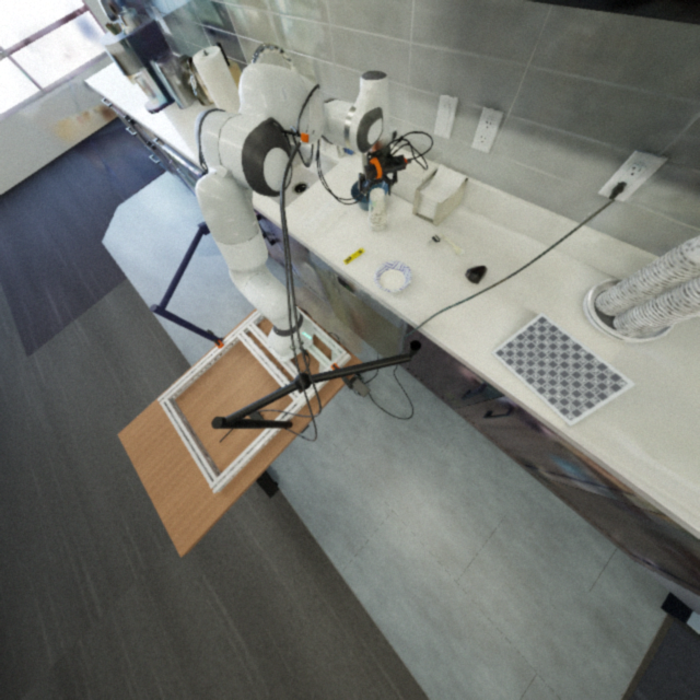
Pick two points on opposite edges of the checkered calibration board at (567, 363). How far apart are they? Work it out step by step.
Physical size ≈ 20.6 cm
Opposite edges: (537, 396), (585, 345)
Size in pixels = √((585 − 537)² + (396 − 345)²) = 70 px
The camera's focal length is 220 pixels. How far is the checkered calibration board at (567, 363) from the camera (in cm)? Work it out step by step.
Depth = focal length × physical size / size in pixels = 220 × 20.6 / 70 = 64.7 cm
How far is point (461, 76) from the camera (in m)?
0.72
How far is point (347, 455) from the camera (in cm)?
152.9
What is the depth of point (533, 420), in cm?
80.9
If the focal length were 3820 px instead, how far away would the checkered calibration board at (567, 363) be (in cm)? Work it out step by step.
Depth = focal length × physical size / size in pixels = 3820 × 20.6 / 70 = 1124.2 cm
